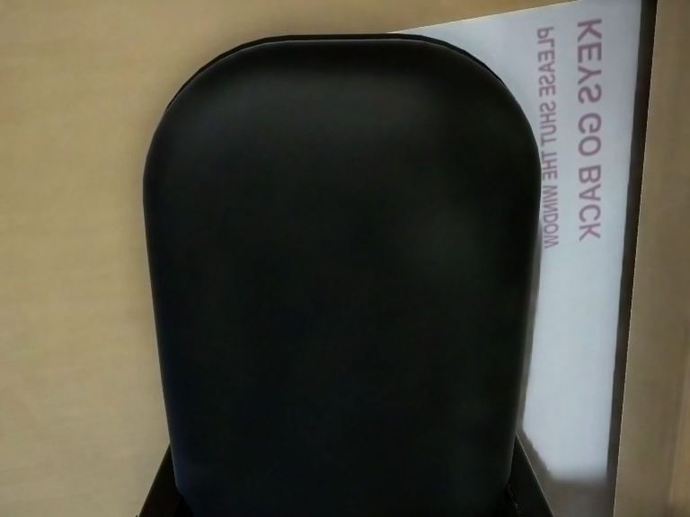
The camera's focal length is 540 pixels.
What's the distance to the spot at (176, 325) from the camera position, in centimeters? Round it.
9
